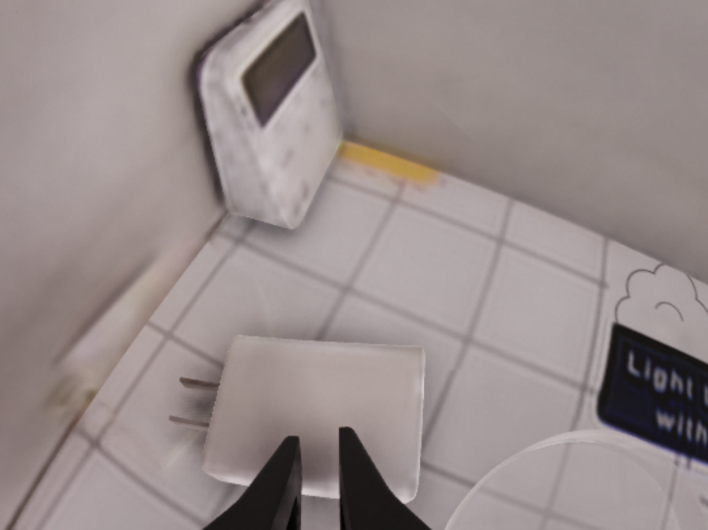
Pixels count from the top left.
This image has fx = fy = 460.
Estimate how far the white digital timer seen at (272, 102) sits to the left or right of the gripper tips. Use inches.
0.7 inches to the left
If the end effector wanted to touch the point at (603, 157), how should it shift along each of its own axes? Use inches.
4.3 inches to the right, 2.5 inches up, 3.1 inches forward
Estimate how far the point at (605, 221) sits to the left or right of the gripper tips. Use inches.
4.9 inches to the right
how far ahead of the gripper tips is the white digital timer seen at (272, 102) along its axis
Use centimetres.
8.3 centimetres
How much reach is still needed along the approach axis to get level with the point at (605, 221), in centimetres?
9.0 centimetres
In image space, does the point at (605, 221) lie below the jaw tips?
no
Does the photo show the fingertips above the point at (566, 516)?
yes
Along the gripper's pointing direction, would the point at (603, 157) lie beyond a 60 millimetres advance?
yes
